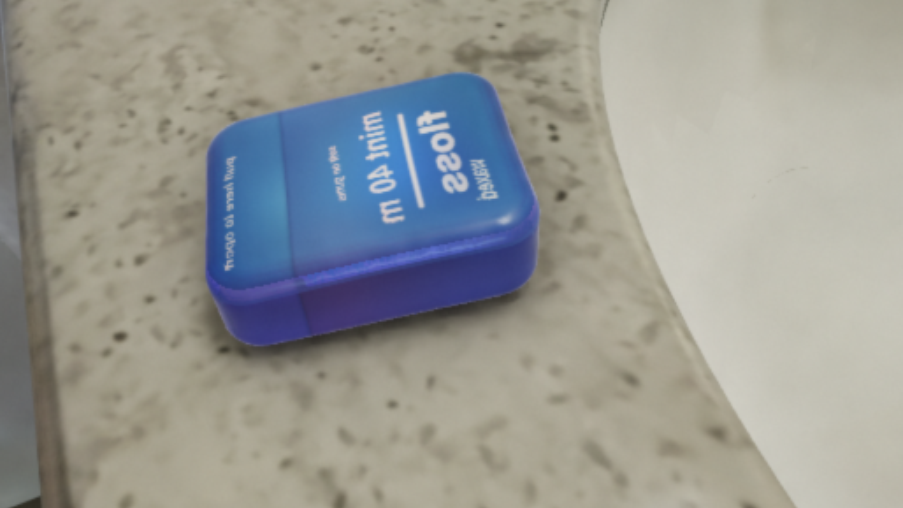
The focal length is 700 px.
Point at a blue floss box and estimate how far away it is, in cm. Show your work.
Pixel: (288, 201)
Edge pixels: (205, 242), (526, 173)
Size in the image = sqrt((526 - 205)^2 + (242 - 173)^2) = 328 px
True size: about 5.0 cm
Depth = focal length * true size / size in the image = 700 * 5.0 / 328 = 10.7 cm
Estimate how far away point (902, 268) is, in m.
0.25
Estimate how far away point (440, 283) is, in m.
0.11
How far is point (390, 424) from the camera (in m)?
0.10
